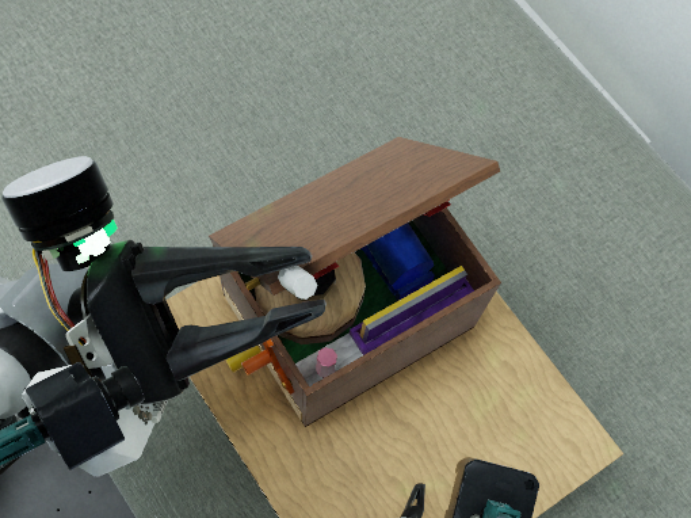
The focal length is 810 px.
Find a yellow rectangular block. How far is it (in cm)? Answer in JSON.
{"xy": [454, 282], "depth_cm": 48.6}
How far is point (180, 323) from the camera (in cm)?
53.8
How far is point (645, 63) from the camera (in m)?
0.891
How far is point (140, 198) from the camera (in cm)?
66.6
